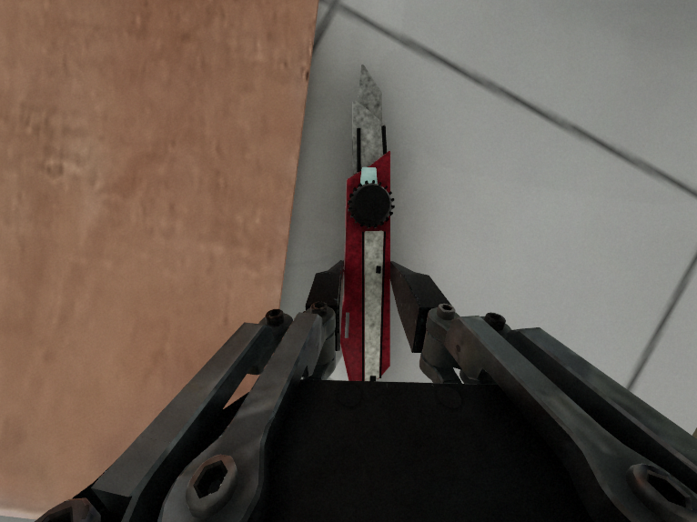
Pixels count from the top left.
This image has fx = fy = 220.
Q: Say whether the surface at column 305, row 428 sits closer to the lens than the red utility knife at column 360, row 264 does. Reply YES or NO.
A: YES
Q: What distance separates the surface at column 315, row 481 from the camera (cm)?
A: 3.1 cm
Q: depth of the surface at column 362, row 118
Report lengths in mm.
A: 128 mm
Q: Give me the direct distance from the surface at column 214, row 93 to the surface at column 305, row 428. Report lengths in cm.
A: 19.4 cm
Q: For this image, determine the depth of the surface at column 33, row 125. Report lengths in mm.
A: 146 mm
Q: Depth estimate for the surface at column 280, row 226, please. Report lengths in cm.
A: 14.7 cm
